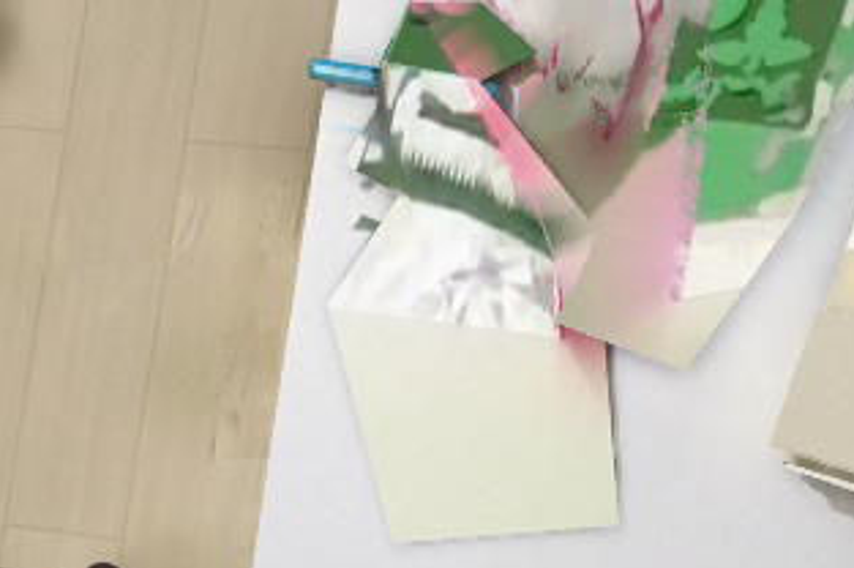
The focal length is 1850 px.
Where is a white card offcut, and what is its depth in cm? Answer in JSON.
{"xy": [459, 405], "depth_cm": 118.5}
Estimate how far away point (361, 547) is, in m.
1.198
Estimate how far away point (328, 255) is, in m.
1.224
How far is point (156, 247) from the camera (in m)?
2.086
